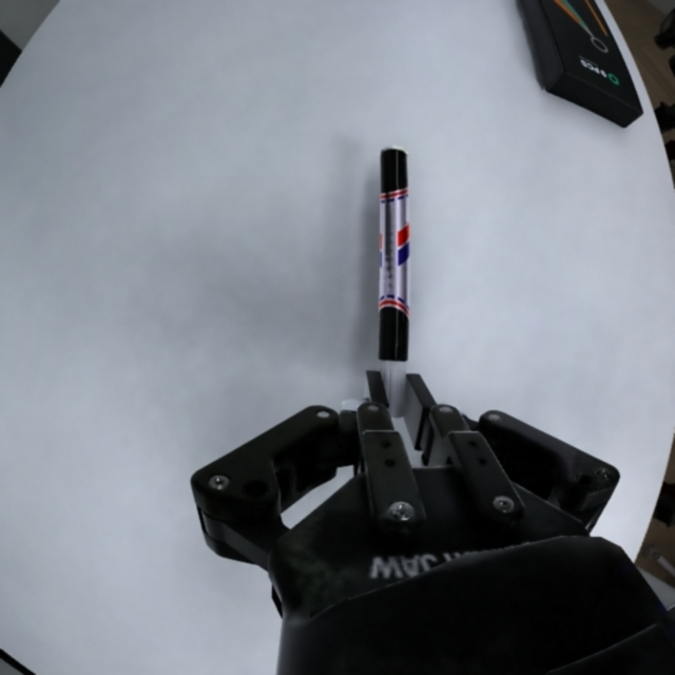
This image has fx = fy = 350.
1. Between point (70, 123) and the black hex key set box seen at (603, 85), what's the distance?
470 mm
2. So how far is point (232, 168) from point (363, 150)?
88 mm
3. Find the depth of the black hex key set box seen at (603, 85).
177 mm
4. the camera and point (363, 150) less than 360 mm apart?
Yes
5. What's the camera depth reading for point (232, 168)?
206 mm
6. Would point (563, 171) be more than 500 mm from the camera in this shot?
No
